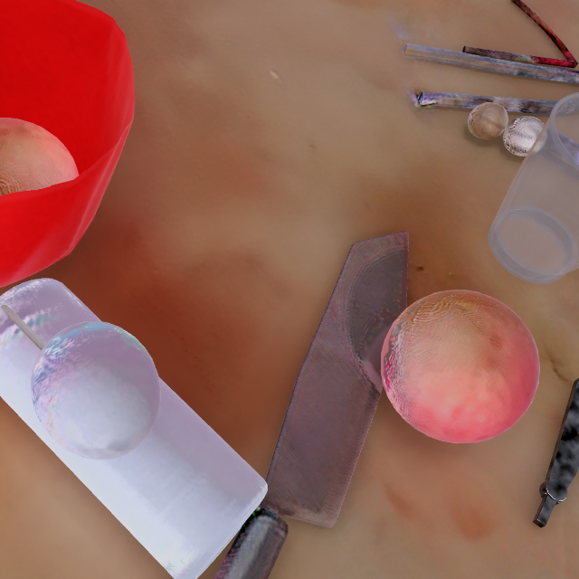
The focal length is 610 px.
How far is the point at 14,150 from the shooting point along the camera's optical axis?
0.289 metres

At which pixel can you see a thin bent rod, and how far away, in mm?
(478, 52), 503 mm

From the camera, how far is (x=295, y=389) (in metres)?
0.310

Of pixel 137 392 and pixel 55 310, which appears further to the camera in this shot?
pixel 55 310

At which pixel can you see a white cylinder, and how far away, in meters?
(84,423), 0.172 meters

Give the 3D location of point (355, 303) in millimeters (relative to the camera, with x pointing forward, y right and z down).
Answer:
(345, 37, 8)

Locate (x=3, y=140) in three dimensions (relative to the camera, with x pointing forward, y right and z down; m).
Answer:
(0.290, -0.135, -0.070)

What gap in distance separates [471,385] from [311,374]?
0.275ft

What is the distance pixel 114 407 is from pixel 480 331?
6.61 inches

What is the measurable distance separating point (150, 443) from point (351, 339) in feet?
0.433

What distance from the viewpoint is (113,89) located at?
0.310m

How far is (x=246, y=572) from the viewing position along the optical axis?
24.9 cm

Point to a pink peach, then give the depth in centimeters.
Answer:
(478,367), 26.7 centimeters

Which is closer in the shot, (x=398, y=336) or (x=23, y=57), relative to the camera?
(x=398, y=336)

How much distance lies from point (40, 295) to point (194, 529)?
0.119 m

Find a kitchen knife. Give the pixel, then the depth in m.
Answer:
(317,444), 0.297 m

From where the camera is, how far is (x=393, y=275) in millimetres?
361

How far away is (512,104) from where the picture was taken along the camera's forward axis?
466 millimetres

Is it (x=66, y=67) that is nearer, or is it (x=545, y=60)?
(x=66, y=67)

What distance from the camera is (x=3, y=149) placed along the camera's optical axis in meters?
0.288

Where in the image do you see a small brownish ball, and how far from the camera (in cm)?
(483, 126), 43.3 cm

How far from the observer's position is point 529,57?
1.673 feet
